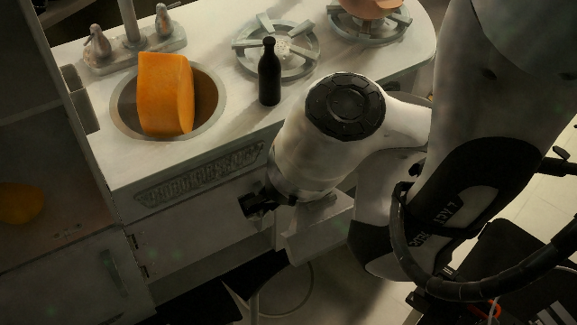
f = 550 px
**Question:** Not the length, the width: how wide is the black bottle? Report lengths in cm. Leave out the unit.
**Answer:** 3.1

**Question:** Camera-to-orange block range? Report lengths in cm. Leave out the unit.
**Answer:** 72.6

